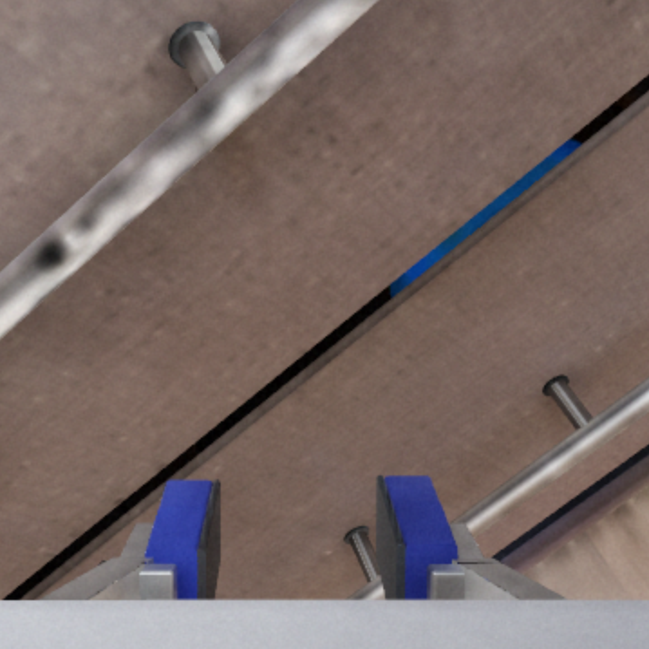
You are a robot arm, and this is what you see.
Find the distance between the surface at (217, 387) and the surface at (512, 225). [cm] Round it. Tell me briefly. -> It comes to 10 centimeters.
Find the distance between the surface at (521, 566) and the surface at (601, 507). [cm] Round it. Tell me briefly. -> It comes to 5 centimeters.
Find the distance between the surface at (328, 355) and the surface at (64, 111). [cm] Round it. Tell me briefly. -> It comes to 12 centimeters.
